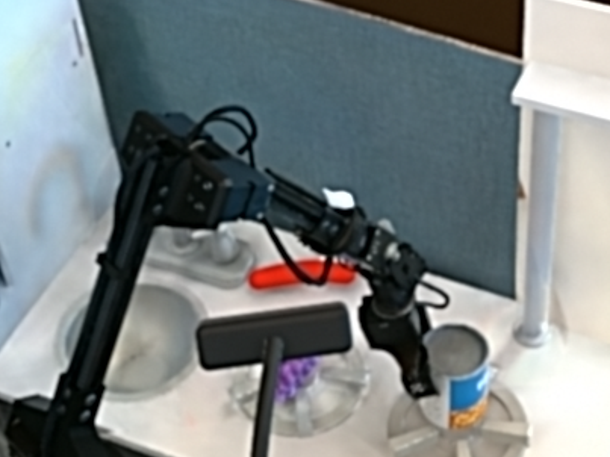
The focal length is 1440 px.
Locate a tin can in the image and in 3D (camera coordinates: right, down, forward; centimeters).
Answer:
[454,342], at (13.6, 10.3, 130.1)

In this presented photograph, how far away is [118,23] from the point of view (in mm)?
1471

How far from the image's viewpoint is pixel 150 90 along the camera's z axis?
60.13 inches

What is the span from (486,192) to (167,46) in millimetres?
356

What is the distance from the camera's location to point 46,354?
1467mm

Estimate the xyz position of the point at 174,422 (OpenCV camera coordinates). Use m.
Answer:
(-0.125, 0.187, 1.399)

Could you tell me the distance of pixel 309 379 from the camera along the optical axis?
1.41 metres

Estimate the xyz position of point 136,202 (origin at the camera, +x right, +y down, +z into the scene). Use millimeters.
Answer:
(-110, -18, 953)

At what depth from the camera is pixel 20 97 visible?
137.2 centimetres

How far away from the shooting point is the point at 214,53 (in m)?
1.44

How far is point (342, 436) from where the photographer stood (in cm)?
137.2

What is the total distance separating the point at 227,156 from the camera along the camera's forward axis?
38.40 inches
